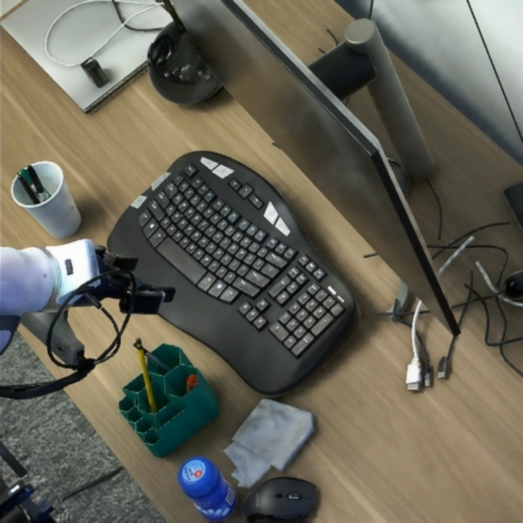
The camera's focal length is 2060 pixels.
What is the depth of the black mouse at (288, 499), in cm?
290.1
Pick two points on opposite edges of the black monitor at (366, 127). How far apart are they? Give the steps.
Actual span ~ 19.3 cm
Edge pixels: (305, 175), (406, 96)
Span in pixels = sqrt((406 - 305)**2 + (175 - 96)**2) = 128 px
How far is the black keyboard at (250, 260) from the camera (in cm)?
310.9
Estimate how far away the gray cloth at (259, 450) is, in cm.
295.6
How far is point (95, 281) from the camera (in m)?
2.729
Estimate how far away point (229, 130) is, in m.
3.338
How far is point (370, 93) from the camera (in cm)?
299.4
